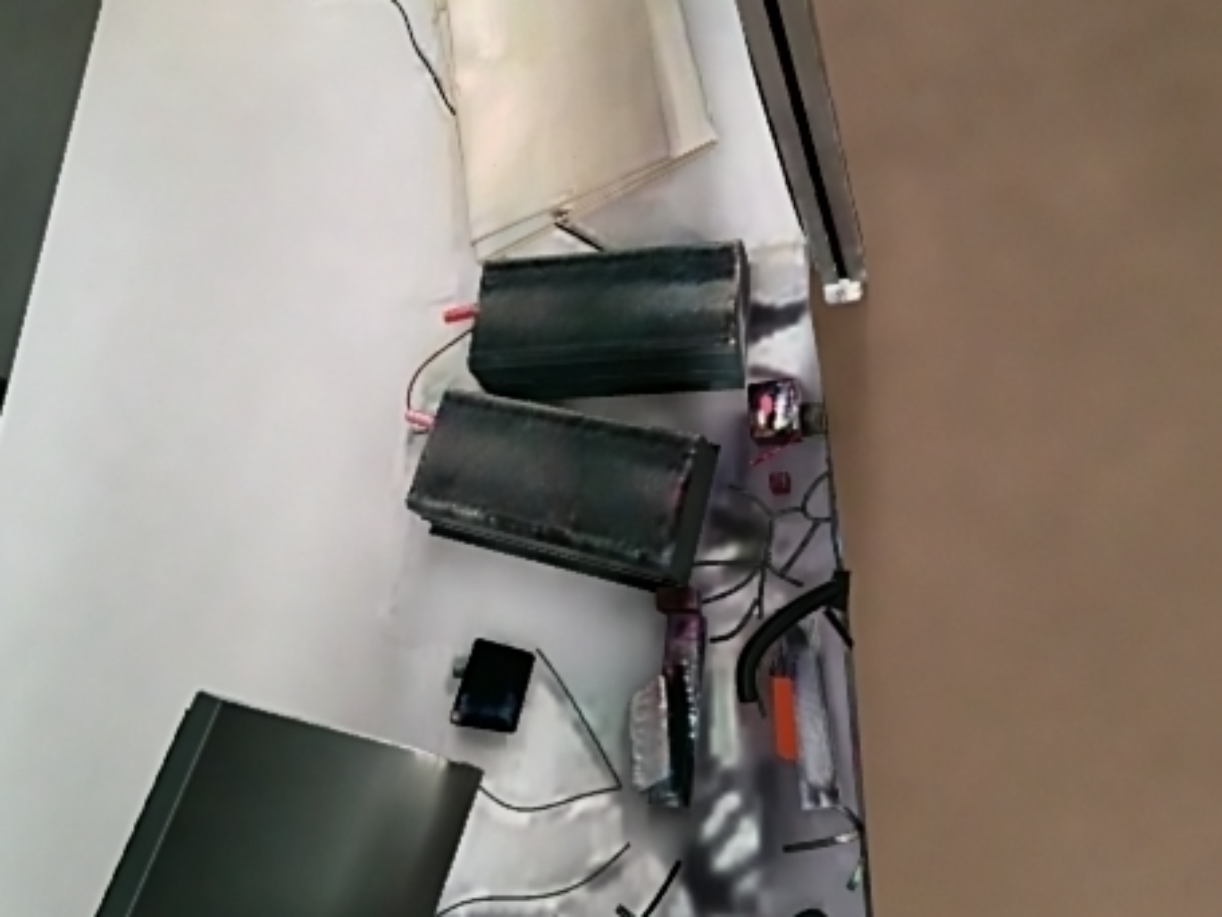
The distance between the lens and the small black box at column 497, row 679 is 948 mm.
The span of the small black box at column 497, row 679 from edge to edge is 57 mm.
